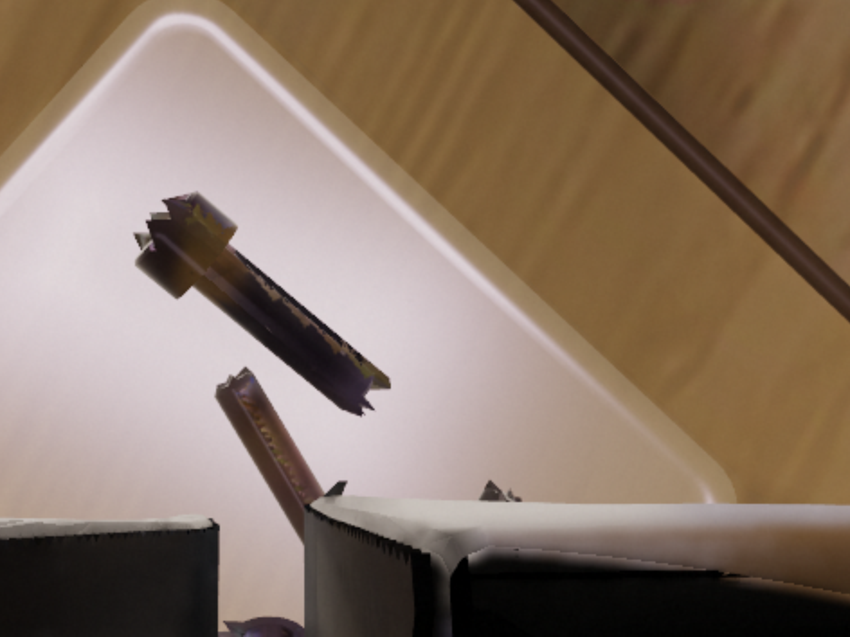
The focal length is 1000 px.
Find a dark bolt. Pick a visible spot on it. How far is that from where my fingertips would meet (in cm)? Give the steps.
Where the fingertips would meet: at (266, 579), depth ≈ 8.6 cm
Dark bolt: at (180, 231), depth ≈ 11.4 cm
Forward = object depth - fingertip depth = 11.4 - 8.6 = 2.8 cm
Right of the fingertips ≈ -1.1 cm
Down from the fingertips ≈ -2.9 cm
Total distance = √(forward² + right² + down²) = √(2.8² + (-1.1)² + (-2.9)²) = 4.2 cm
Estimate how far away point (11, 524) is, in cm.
3.4
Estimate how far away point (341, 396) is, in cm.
12.0
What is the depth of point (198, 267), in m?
0.114
